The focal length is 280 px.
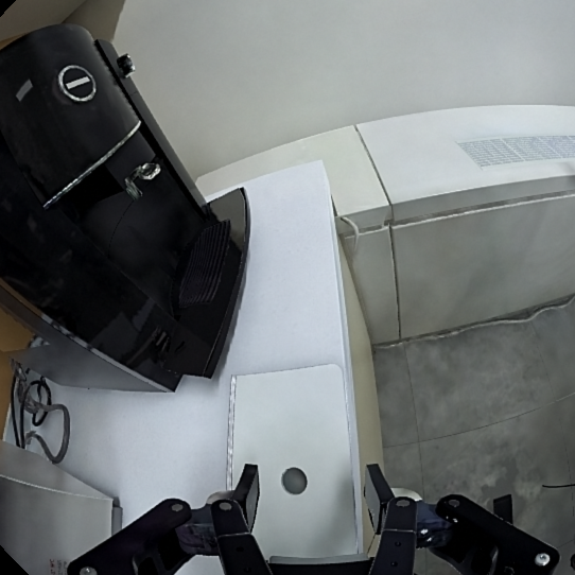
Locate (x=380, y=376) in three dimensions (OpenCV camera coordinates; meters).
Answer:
(0.361, 0.350, 1.010)

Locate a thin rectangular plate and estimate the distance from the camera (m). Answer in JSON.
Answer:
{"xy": [229, 469], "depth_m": 0.179}

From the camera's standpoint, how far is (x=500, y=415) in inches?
28.39

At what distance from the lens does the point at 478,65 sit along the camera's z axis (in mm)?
526

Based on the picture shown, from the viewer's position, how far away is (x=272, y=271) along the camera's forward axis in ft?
1.06

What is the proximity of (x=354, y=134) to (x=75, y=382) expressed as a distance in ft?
2.90

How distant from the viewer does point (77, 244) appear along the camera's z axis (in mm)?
164

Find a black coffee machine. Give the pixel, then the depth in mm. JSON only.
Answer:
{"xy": [57, 109], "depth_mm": 122}

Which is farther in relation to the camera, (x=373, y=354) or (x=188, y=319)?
(x=373, y=354)

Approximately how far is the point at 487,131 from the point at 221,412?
2.878ft

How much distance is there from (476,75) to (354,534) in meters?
1.10

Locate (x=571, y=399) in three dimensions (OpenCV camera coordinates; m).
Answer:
(1.071, 0.444, 0.593)

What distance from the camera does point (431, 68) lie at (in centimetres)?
58.1

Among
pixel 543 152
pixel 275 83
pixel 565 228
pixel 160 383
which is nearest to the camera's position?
pixel 160 383

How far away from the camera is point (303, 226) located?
0.35 m

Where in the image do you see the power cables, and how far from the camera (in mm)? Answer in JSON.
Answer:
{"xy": [49, 403], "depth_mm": 337}

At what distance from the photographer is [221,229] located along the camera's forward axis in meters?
0.33

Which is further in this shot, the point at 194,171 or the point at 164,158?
the point at 194,171

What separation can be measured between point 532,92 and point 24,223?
1.30 metres

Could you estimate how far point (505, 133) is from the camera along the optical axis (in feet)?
1.68
